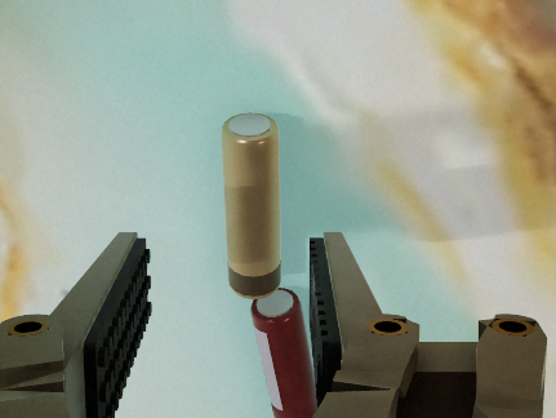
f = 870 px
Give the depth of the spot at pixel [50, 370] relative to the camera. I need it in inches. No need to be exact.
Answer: 5 in.
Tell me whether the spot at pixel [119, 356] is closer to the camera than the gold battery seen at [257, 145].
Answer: Yes.
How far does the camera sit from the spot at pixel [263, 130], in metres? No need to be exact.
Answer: 0.20 m.
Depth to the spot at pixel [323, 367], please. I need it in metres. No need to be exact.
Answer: 0.14 m.
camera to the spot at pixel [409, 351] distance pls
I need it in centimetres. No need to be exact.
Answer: 12 cm.
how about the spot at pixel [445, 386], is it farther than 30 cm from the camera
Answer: No.
